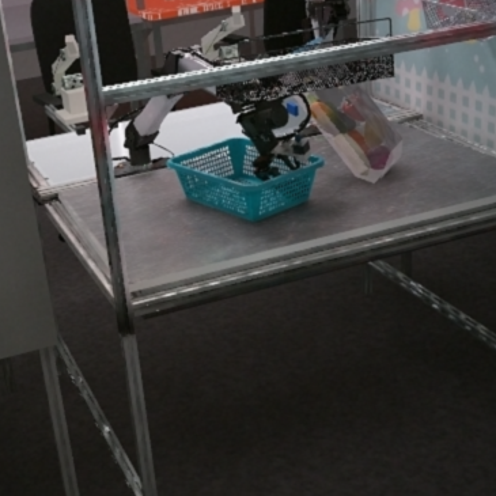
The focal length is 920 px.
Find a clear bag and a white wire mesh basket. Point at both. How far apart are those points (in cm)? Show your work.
Clear bag: at (373, 144), depth ≈ 236.3 cm
White wire mesh basket: at (447, 7), depth ≈ 237.1 cm
Offset across the image ≈ 40.6 cm
Depth offset = 237.1 - 236.3 = 0.8 cm
Total distance = √(offset across the image² + depth offset²) = √(40.6² + 0.8²) = 40.6 cm
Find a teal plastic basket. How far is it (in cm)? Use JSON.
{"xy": [248, 195], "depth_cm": 218.9}
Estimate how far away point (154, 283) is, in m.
2.01
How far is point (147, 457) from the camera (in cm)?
214.3
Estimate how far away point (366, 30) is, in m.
3.07
